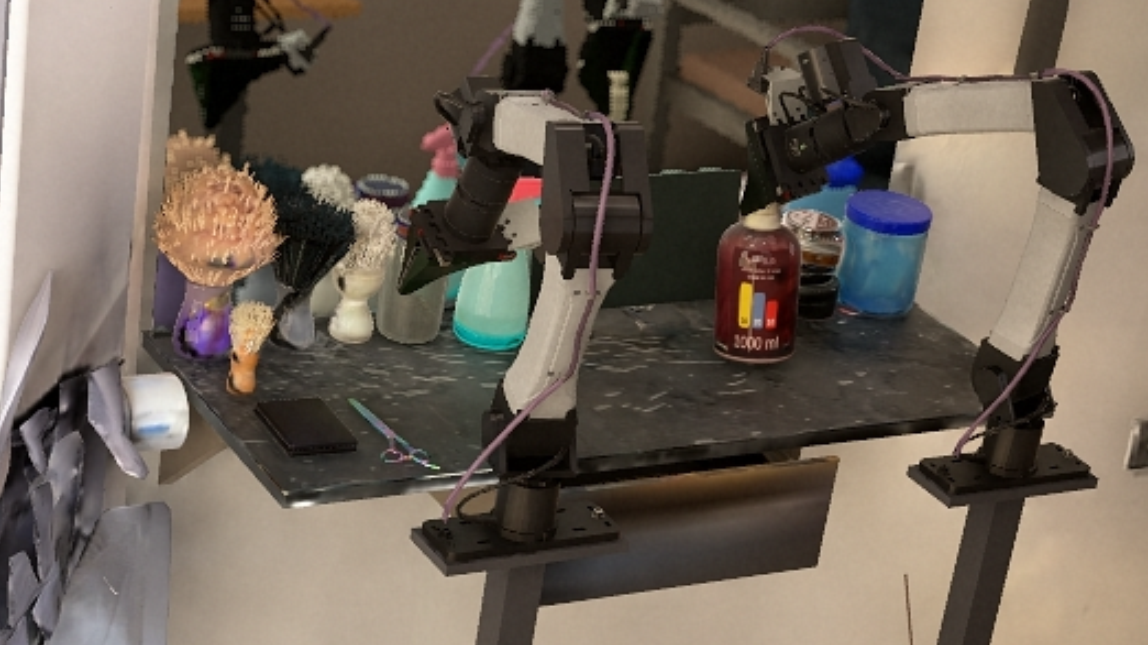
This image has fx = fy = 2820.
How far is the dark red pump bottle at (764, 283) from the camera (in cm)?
333.0
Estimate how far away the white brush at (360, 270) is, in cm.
329.3
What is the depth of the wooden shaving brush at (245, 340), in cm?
309.0
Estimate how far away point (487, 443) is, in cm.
279.8
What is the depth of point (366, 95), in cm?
319.6
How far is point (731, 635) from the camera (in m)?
3.848
